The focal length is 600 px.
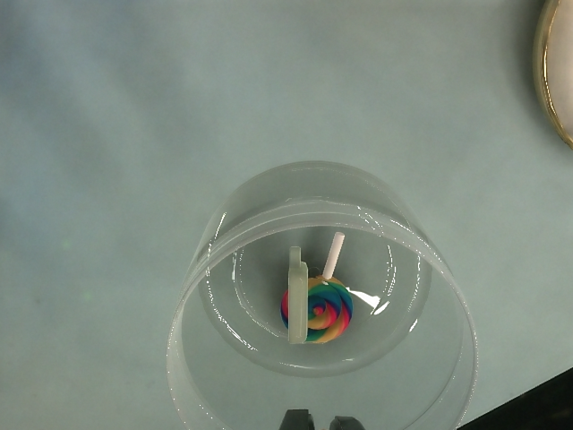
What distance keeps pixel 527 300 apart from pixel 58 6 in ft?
0.62

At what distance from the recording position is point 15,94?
19.8 cm

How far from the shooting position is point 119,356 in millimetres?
226

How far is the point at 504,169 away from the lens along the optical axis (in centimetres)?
20.3

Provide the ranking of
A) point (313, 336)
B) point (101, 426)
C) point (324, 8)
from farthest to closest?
point (101, 426), point (313, 336), point (324, 8)

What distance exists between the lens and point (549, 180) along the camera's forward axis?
0.670 feet

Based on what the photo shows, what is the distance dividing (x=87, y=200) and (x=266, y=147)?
0.213ft

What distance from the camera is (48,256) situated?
0.704 feet

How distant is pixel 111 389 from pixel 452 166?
0.495 feet

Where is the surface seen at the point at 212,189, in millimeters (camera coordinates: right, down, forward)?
(-25, -9, 207)

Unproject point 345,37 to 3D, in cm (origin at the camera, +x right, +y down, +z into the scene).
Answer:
(1.9, -5.6, 19.1)

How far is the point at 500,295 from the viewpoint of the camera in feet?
0.71

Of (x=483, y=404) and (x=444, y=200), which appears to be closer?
(x=444, y=200)

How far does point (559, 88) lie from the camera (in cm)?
19.3

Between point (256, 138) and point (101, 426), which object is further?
point (101, 426)

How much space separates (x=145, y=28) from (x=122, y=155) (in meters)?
0.04

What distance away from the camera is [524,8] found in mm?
188
